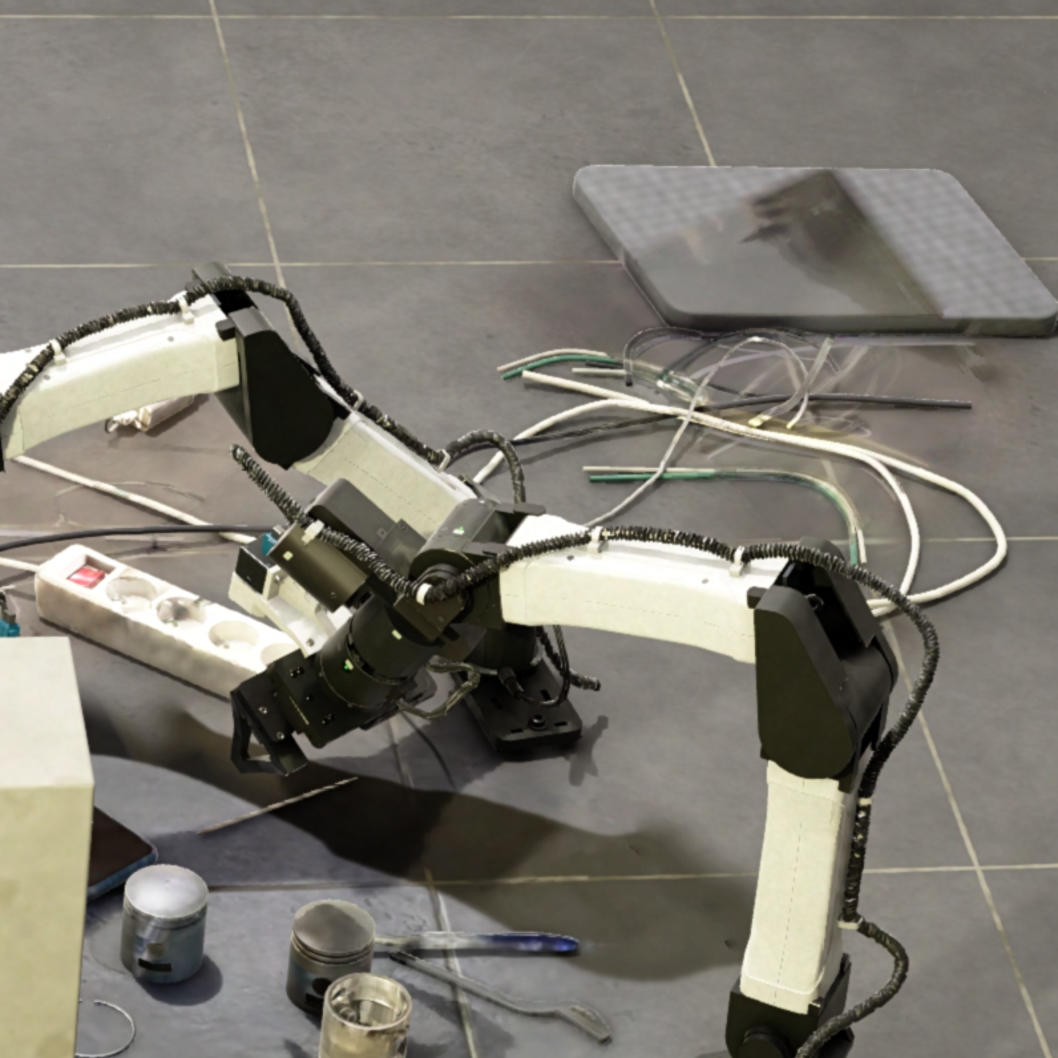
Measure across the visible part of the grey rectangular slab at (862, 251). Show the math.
Actual size ≈ 34.9 cm
Endpoints: (611, 248), (1016, 253)
Size in pixels = √((1016 − 611)² + (253 − 248)²) = 405 px
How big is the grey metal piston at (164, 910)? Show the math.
Actual size ≈ 8.1 cm
Endpoints: (159, 982), (168, 865)
Size in pixels = √((168 − 159)² + (982 − 865)²) = 117 px
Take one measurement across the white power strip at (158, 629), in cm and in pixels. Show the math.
Actual size ≈ 6.3 cm
Endpoints: (144, 662), (177, 587)
Size in pixels = √((177 − 144)² + (662 − 587)²) = 82 px
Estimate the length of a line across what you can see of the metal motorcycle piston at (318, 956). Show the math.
Actual size ≈ 5.7 cm
Endpoints: (289, 953), (371, 963)
Size in pixels = √((371 − 289)² + (963 − 953)²) = 83 px
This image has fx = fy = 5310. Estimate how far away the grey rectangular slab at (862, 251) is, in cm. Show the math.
Distance from the camera = focal length × actual size / size in pixels = 5310 × 34.9 / 405 = 457.6 cm
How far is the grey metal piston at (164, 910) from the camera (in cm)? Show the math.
Distance from the camera = focal length × actual size / size in pixels = 5310 × 8.1 / 117 = 367.6 cm
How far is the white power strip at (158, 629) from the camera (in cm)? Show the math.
Distance from the camera = focal length × actual size / size in pixels = 5310 × 6.3 / 82 = 408.0 cm
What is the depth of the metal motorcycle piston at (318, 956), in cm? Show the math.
Distance from the camera = focal length × actual size / size in pixels = 5310 × 5.7 / 83 = 364.7 cm
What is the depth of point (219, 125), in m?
4.607
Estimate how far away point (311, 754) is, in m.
3.912
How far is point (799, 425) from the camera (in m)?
4.315
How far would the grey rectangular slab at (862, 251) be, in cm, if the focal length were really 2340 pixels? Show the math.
Distance from the camera = focal length × actual size / size in pixels = 2340 × 34.9 / 405 = 201.6 cm
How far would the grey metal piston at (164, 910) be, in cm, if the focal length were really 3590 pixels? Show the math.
Distance from the camera = focal length × actual size / size in pixels = 3590 × 8.1 / 117 = 248.5 cm
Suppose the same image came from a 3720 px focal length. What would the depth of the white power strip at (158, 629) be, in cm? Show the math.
Distance from the camera = focal length × actual size / size in pixels = 3720 × 6.3 / 82 = 285.8 cm
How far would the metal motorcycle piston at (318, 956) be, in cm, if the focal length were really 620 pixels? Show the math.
Distance from the camera = focal length × actual size / size in pixels = 620 × 5.7 / 83 = 42.6 cm
